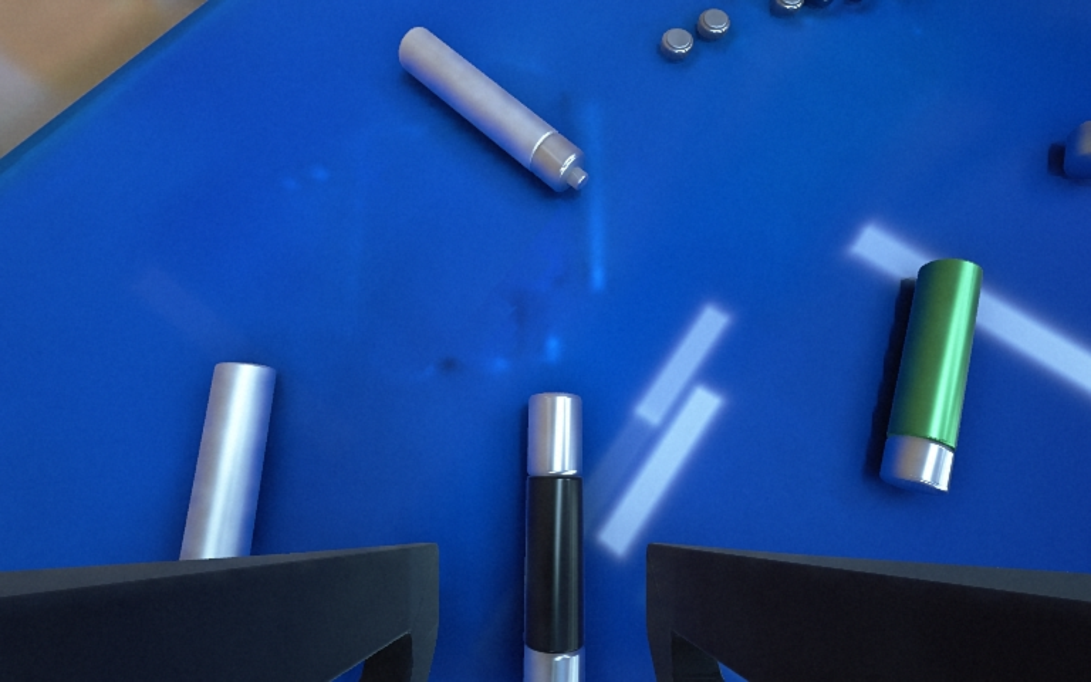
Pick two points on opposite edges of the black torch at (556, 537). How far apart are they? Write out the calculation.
Actual size ≈ 1.2 cm
Endpoints: (525, 537), (583, 537)
Size in pixels = 583 - 525 = 58 px
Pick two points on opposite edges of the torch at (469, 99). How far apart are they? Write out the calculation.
Actual size ≈ 1.2 cm
Endpoints: (459, 113), (488, 76)
Size in pixels = sqrt((488 - 459)^2 + (113 - 76)^2) = 47 px
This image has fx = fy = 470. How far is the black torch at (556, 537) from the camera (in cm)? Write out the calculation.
Distance = focal length * actual size / size in pixels = 470 * 1.2 / 58 = 9.7 cm
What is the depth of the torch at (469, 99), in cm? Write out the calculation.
Distance = focal length * actual size / size in pixels = 470 * 1.2 / 47 = 12.0 cm
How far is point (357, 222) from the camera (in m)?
0.132
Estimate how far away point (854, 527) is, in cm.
10.9
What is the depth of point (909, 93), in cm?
14.3
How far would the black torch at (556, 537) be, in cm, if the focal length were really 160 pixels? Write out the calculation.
Distance = focal length * actual size / size in pixels = 160 * 1.2 / 58 = 3.3 cm
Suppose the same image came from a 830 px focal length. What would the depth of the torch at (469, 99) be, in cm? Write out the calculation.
Distance = focal length * actual size / size in pixels = 830 * 1.2 / 47 = 21.2 cm
